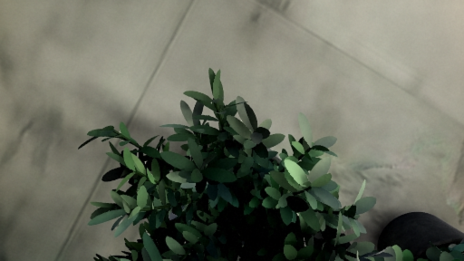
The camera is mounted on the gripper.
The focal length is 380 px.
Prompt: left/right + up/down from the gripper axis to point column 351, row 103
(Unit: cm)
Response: It's 7.6 cm to the right and 5.1 cm up in the gripper's frame.

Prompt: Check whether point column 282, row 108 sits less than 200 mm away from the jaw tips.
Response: yes

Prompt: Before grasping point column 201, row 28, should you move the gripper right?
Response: no

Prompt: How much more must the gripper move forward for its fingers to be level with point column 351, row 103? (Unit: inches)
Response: 3.3 in from the fingertips.

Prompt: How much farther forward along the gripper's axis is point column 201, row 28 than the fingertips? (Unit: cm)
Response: Something like 8.3 cm.

